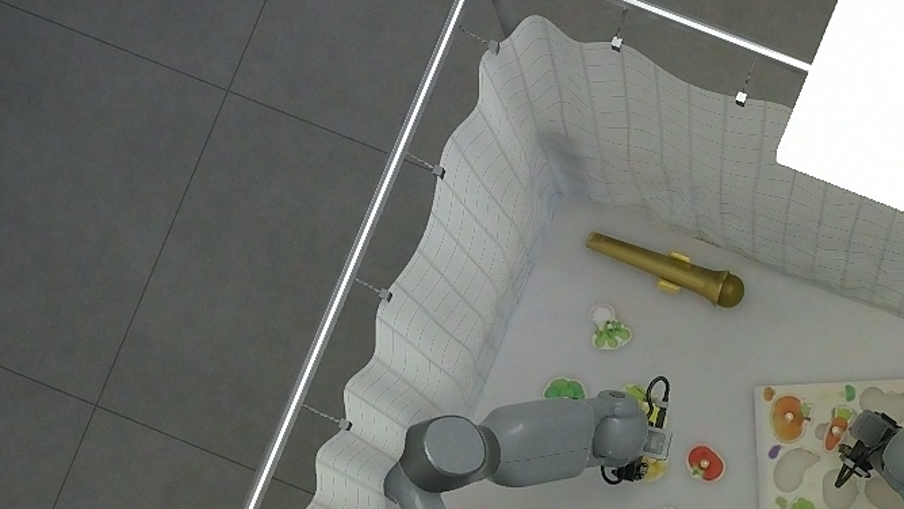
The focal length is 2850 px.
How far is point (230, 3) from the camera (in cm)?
503.4
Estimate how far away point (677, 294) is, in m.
4.168
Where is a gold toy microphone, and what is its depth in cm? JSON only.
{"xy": [712, 280], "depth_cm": 411.9}
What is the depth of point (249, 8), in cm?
503.1
